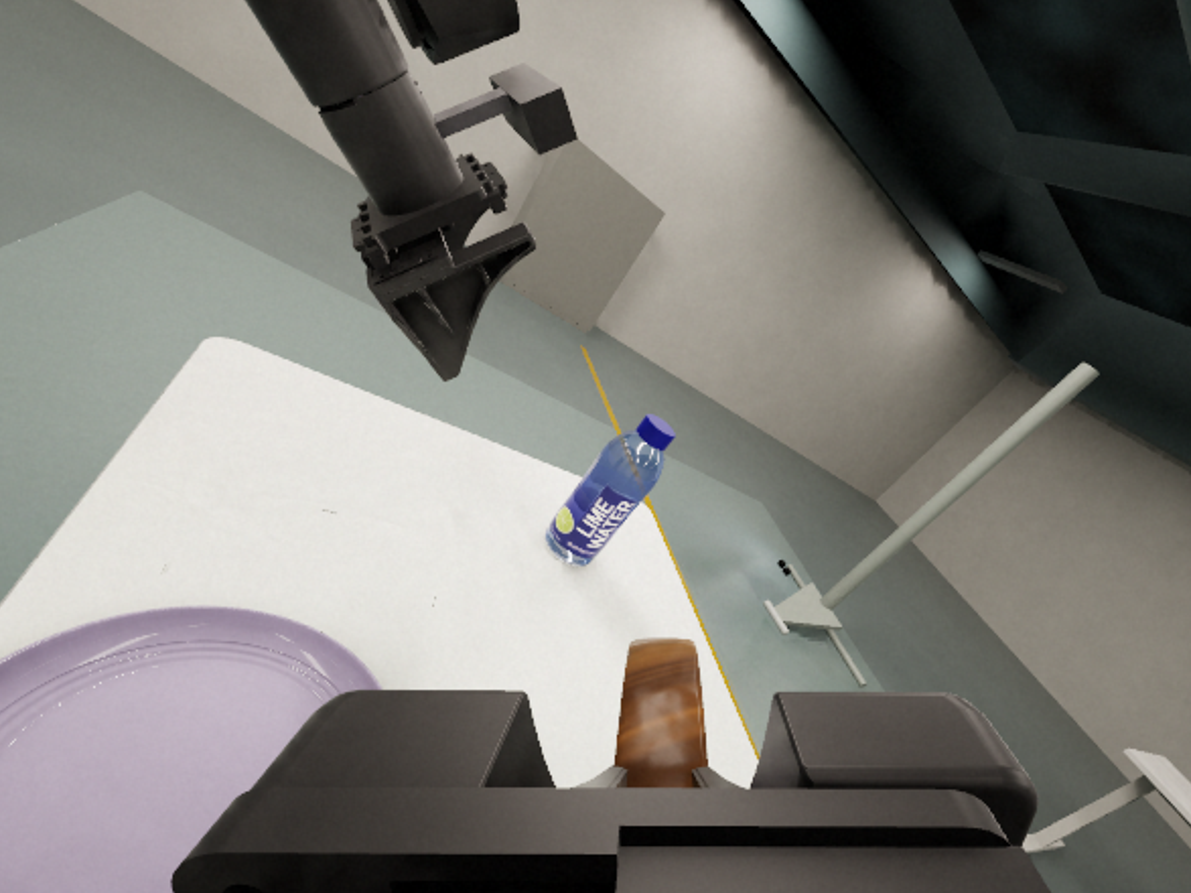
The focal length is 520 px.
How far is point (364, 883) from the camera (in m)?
0.036
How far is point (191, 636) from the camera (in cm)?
32.5
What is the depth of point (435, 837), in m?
0.036
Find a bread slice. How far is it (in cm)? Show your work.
Location: (668, 735)
Endpoints: (619, 712), (704, 712)
Span in pixels = 704 - 619 = 85 px
Real span ≈ 2.3 cm
Depth = focal length × real span / span in pixels = 520 × 2.3 / 85 = 14.1 cm
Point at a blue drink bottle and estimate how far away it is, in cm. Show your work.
Location: (629, 453)
Endpoints: (560, 558), (663, 421)
Span in pixels = √((663 - 560)² + (558 - 421)²) = 171 px
Real span ≈ 20.7 cm
Depth = focal length × real span / span in pixels = 520 × 20.7 / 171 = 62.9 cm
